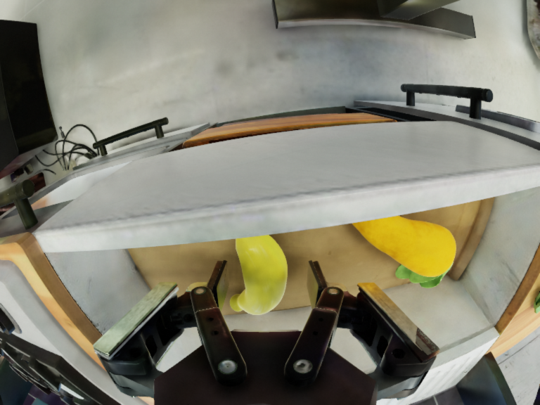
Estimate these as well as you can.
Input: Should you shift left or right to be lined up with the drawer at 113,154?
Output: left
Input: How far does the hand have to reach forward to get level with the drawer? Answer in cm. Leave out the unit.
Output: 28.9
Input: Describe the move, relative to the hand, that would put the fingertips at the point at 334,134. Answer in cm. Leave out the unit. Positive means right and up and forward.
Output: (5.0, 9.7, 2.4)
Input: Quick check: fingertips to the point at 237,264, along the approach axis, how far? Answer in cm. Leave out the unit.
Output: 1.4
Input: From the tips of the fingers, how far forward along the approach axis is the point at 283,137? Answer in cm. Leave out the unit.
Output: 3.7
